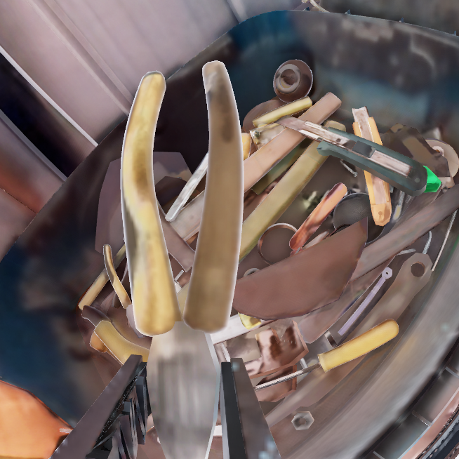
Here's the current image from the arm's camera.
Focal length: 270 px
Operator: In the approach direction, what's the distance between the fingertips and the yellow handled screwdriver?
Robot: About 11.2 centimeters along the axis.
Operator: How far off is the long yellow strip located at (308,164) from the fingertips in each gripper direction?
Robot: Looks like 12.5 centimeters to the right, 12.2 centimeters up and 22.1 centimeters forward.
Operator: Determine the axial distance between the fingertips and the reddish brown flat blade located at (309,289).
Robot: 14.1 centimeters or so.
